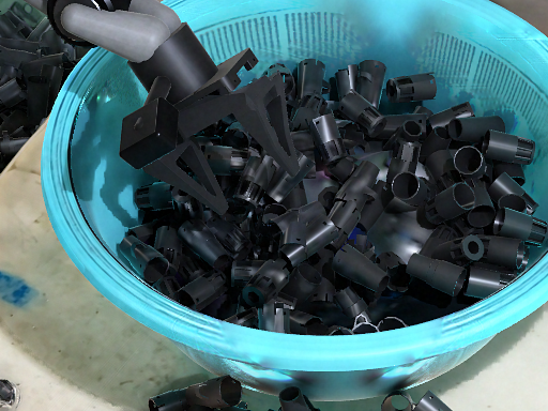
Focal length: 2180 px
estimated depth of the spot at (x=460, y=148) (feet) ... 6.0
Euclidean distance the spot at (x=70, y=132) to the spot at (x=252, y=126) (feet) ... 0.6
depth to the spot at (x=252, y=126) (feet) ... 5.5
